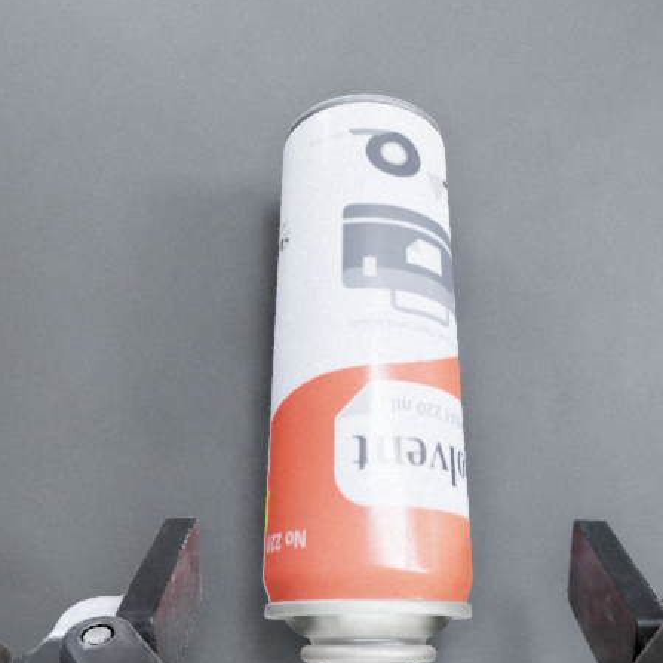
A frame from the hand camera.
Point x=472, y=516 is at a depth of 20.9 cm.
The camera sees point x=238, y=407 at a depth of 22.4 cm.
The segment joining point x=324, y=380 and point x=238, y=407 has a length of 5.9 cm.
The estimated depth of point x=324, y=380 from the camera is 17.4 cm.
